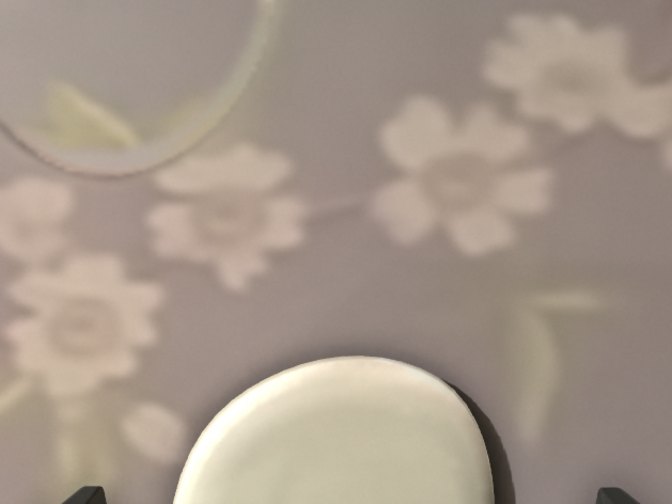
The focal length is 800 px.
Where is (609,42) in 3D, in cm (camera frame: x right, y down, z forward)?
(4.5, -3.5, 13.2)

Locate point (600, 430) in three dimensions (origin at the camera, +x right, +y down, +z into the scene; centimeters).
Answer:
(4.4, 3.0, 13.1)

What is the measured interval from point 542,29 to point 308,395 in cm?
7.1

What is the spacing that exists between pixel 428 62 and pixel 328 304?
0.04 metres

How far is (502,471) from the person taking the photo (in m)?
0.13

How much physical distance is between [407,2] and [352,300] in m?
0.05

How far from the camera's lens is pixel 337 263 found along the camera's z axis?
13.1 centimetres

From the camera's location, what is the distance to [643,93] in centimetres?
13.2

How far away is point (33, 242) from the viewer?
0.13 metres

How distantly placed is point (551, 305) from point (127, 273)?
0.07 metres

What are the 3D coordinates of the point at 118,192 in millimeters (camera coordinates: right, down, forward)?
(-36, -10, 132)

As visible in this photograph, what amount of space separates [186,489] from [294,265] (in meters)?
0.04

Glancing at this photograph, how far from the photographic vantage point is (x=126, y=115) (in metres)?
0.13

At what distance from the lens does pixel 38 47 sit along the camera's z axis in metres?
0.13

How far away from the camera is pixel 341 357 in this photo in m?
0.13

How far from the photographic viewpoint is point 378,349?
0.13 meters

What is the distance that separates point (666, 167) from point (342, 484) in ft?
0.24

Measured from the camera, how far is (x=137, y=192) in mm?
132
